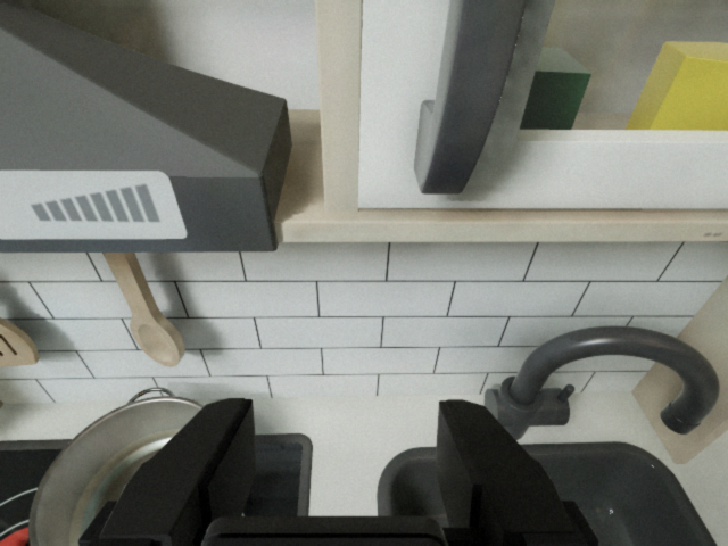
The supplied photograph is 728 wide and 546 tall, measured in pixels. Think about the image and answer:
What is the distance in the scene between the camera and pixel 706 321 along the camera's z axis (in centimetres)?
30.8

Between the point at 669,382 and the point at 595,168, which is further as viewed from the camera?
the point at 669,382

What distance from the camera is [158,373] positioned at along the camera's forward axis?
34.9 centimetres

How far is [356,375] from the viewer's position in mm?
361

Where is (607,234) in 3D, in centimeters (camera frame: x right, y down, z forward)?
(8.4, -1.3, 14.0)

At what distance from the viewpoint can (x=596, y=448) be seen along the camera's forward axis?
34.4 centimetres

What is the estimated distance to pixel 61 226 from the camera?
0.126 meters

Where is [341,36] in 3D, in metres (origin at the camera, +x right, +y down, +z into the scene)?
(-0.006, -0.060, 0.103)

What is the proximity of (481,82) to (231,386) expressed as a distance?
13.58 inches

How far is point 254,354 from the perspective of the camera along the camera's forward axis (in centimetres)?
33.6

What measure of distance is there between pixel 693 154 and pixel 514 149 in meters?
0.058

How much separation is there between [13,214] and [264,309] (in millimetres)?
188

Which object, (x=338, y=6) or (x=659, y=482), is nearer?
(x=338, y=6)

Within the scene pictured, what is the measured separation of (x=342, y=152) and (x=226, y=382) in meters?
0.296

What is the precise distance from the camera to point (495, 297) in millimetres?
301

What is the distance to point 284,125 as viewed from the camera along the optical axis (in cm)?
15.9

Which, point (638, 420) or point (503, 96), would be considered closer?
point (503, 96)
